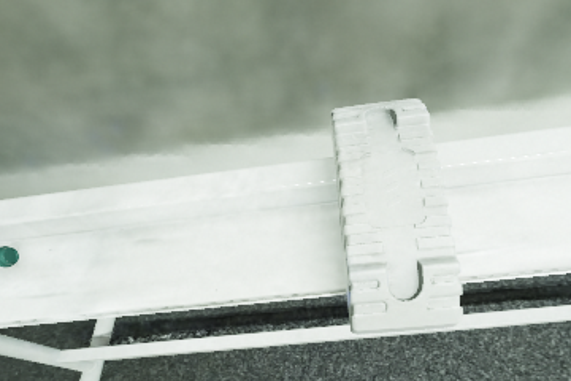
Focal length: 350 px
Is the whiteboard eraser at (414, 240)'s width bigger than 3 centimeters? Return a boolean.
True
Can u tell how long the whiteboard eraser at (414, 240) is
I need it in centimeters. Digits only.
12.9
Which of the whiteboard eraser at (414, 240) or the marker at (10, 254) is the shorter distance from the camera?
whiteboard eraser
